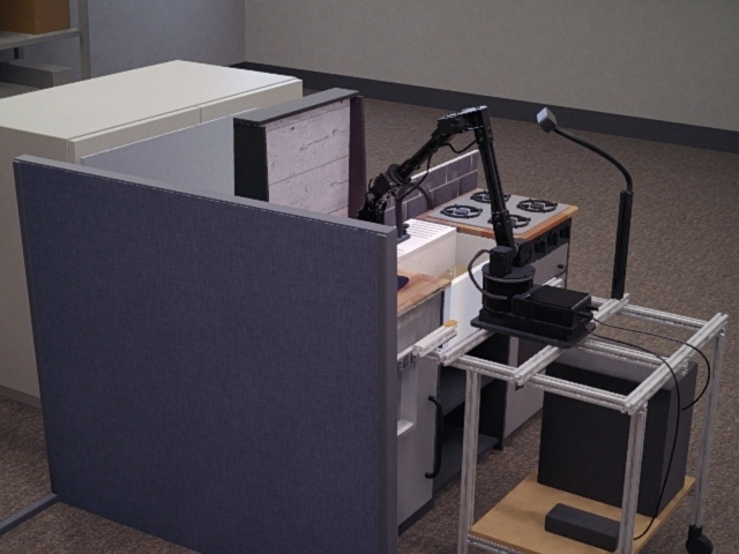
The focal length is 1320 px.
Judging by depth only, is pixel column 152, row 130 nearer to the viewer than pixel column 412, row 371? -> Nope
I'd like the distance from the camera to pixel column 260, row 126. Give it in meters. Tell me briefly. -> I'd say 2.40 metres.
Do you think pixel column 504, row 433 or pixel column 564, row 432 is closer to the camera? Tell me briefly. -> Pixel column 564, row 432 is the nearer one.
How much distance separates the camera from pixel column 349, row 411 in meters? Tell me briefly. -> Maybe 2.33 metres.
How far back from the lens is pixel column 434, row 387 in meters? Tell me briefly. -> It's roughly 2.75 metres from the lens.
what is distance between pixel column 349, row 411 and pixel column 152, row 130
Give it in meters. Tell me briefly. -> Estimated: 1.12 metres.
